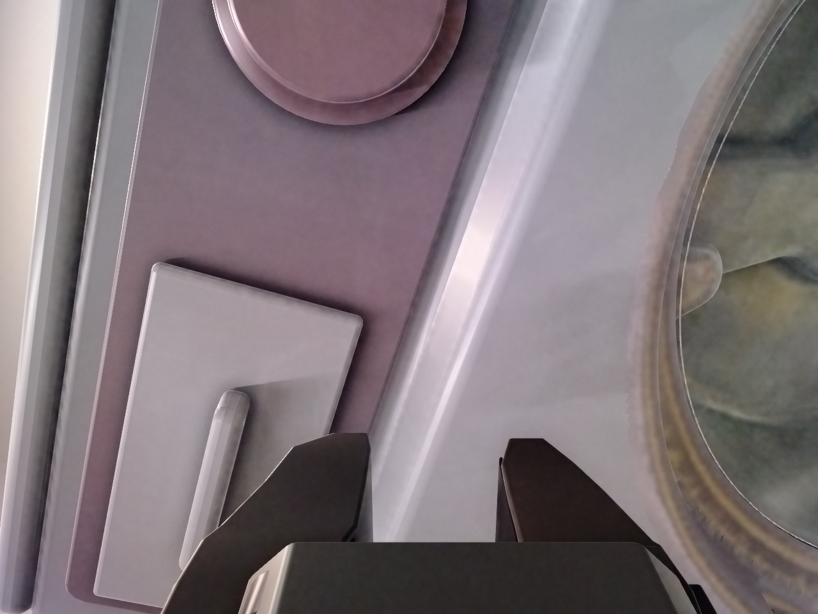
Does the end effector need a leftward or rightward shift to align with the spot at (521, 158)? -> right
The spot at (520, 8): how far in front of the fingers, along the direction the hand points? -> 2.0 inches
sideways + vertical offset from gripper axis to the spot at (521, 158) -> 0.8 inches right, then 1.9 inches up
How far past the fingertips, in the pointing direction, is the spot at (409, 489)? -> 1.4 inches
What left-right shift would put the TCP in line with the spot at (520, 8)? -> 0.8 inches right
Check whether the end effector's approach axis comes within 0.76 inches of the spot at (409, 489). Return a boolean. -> false
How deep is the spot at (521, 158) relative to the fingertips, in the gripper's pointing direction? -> 1.5 inches
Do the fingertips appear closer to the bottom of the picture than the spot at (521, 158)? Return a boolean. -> true
